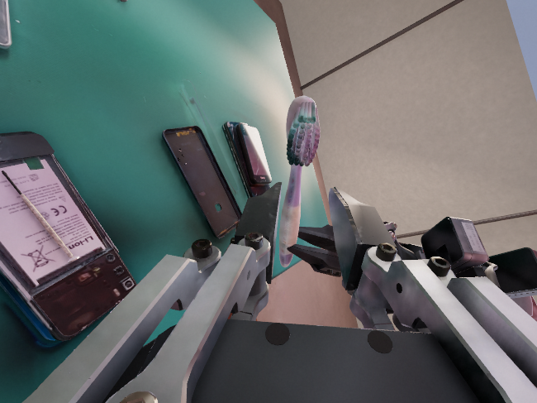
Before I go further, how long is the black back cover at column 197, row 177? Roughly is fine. 17 centimeters.
